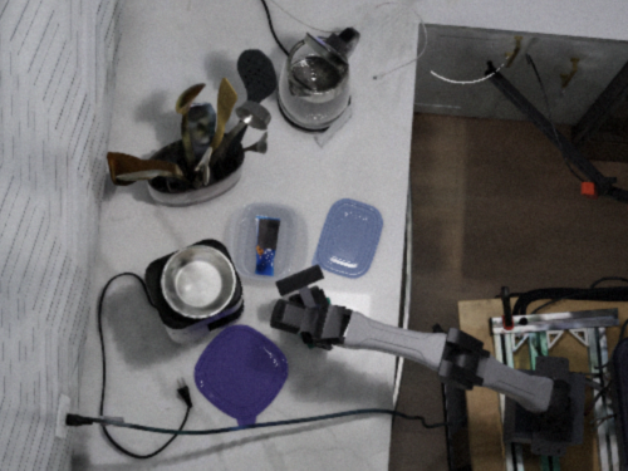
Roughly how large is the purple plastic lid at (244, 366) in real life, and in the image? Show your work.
Actual size ≈ 17.3 cm
Edge pixels: (213, 405), (268, 338)
Apparent size = √((268 − 213)² + (405 − 338)²) = 87 px
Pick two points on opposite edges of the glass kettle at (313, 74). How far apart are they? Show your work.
Actual size ≈ 14.3 cm
Edge pixels: (281, 69), (351, 81)
Apparent size = √((351 − 281)² + (81 − 69)²) = 71 px
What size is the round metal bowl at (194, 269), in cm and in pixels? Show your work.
Actual size ≈ 14.0 cm
Edge pixels: (161, 281), (236, 281)
Apparent size = 236 − 161 = 75 px
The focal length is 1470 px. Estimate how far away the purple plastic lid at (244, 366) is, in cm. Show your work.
Distance = focal length × actual size / apparent size = 1470 × 17.3 / 87 = 292.3 cm
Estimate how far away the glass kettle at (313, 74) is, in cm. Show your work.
Distance = focal length × actual size / apparent size = 1470 × 14.3 / 71 = 296.1 cm
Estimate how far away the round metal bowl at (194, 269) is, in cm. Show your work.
Distance = focal length × actual size / apparent size = 1470 × 14.0 / 75 = 274.4 cm
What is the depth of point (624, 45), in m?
3.284
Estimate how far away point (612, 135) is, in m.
3.757
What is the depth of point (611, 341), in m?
3.208
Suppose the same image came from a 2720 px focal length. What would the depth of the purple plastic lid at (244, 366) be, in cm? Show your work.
Distance = focal length × actual size / apparent size = 2720 × 17.3 / 87 = 540.9 cm
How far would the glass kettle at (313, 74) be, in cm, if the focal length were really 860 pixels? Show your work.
Distance = focal length × actual size / apparent size = 860 × 14.3 / 71 = 173.2 cm
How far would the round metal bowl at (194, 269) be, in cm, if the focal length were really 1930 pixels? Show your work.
Distance = focal length × actual size / apparent size = 1930 × 14.0 / 75 = 360.3 cm
